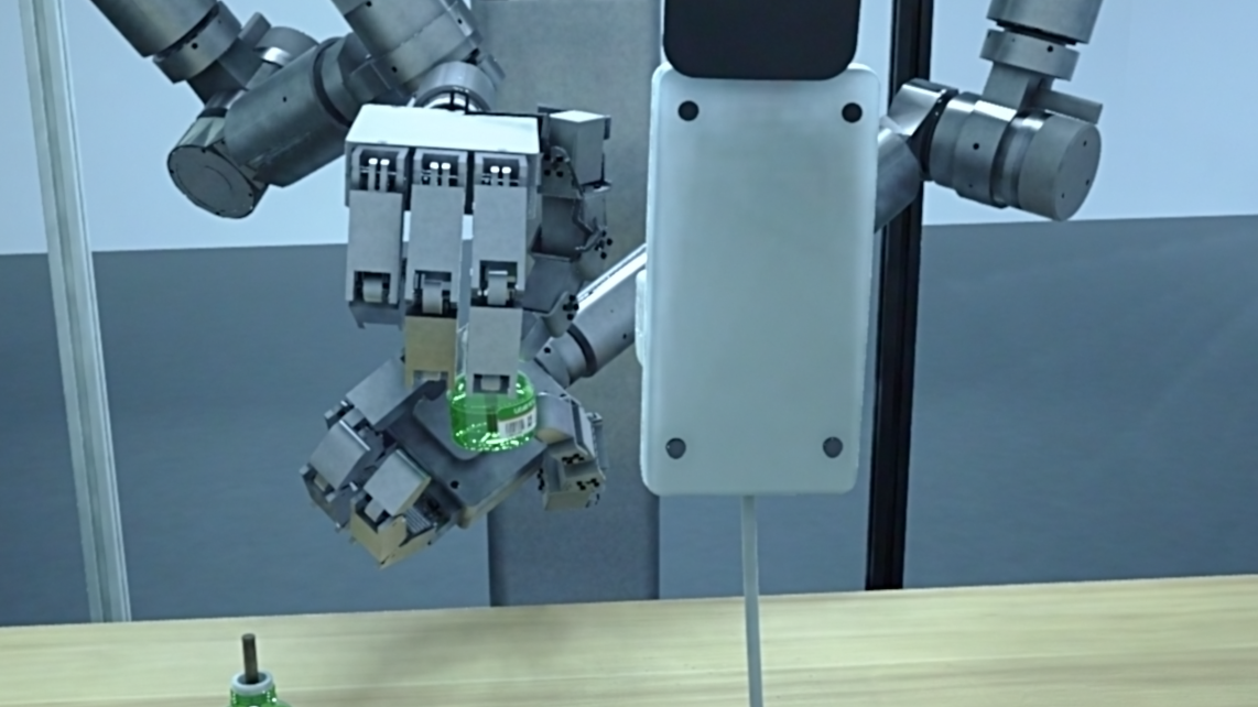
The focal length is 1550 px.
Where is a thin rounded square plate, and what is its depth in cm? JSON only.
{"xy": [801, 7], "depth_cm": 59.2}
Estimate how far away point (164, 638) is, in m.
0.959
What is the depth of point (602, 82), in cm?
114.1
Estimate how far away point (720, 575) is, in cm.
274.9
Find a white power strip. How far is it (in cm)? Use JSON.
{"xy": [735, 170], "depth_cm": 61.8}
